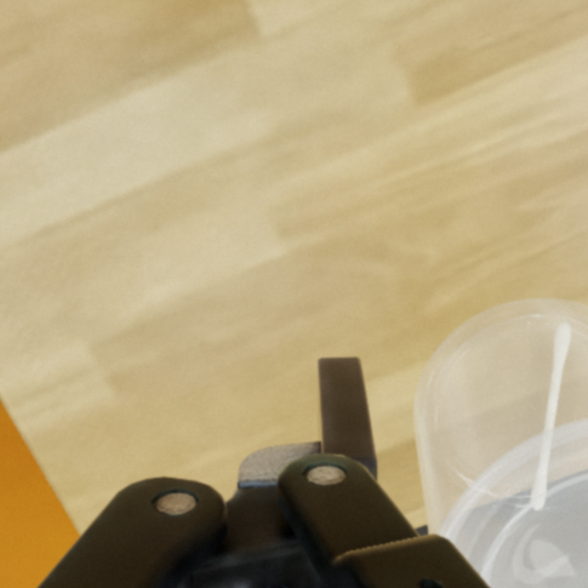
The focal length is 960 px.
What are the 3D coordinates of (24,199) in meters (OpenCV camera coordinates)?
(-0.086, -0.030, 0.306)

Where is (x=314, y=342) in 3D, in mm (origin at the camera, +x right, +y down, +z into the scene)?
(7, 16, 322)

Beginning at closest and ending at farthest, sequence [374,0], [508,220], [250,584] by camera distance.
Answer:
[250,584] < [374,0] < [508,220]

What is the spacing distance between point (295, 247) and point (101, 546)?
0.211m

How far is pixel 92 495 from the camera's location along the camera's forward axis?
13.53 inches

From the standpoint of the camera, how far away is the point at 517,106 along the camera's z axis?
0.965 ft

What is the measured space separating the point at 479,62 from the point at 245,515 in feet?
0.670

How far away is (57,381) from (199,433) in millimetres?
52

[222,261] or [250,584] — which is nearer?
[250,584]

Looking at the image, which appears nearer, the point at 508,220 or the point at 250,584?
the point at 250,584

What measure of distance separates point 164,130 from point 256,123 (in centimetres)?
2.9

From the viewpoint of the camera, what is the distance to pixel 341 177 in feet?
0.992

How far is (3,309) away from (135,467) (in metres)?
0.072

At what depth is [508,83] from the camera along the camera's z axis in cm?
29.2

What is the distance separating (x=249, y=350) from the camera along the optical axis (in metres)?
0.323

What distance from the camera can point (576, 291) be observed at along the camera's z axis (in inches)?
12.40

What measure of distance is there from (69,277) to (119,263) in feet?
0.057

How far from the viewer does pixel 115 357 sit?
0.325 m

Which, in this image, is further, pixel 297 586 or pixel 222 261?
pixel 222 261

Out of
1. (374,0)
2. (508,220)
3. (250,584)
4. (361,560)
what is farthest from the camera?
(508,220)

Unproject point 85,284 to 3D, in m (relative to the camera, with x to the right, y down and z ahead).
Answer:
(-0.069, -0.003, 0.316)

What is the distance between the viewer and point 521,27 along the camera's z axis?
0.939 feet

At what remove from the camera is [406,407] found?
330 millimetres
